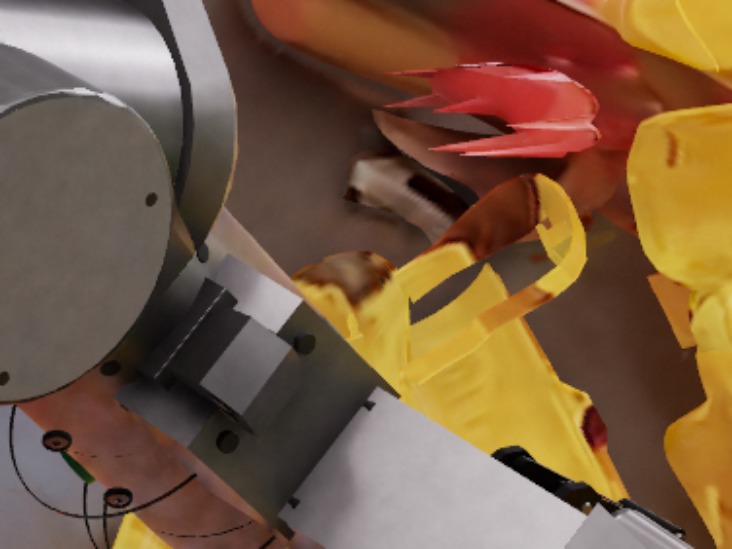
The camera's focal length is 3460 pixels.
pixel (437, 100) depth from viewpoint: 1.20 m
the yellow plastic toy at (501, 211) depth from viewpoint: 1.14 m
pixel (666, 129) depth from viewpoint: 1.15 m
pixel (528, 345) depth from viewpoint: 1.16 m
